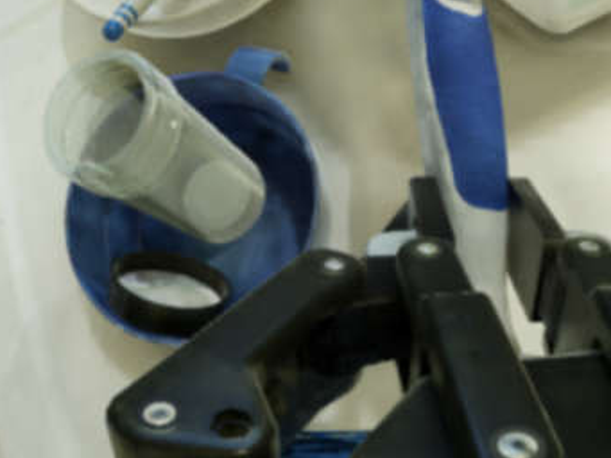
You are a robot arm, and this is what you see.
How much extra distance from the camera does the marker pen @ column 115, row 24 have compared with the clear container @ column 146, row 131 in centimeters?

6.5 centimetres

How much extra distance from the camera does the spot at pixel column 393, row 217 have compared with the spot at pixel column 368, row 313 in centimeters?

15.2 centimetres

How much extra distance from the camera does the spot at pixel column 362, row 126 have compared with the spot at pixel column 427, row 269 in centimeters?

16.6 centimetres

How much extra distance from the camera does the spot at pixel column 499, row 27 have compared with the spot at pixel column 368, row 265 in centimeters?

14.5 centimetres

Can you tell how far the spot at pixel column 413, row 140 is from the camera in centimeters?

27.6 centimetres

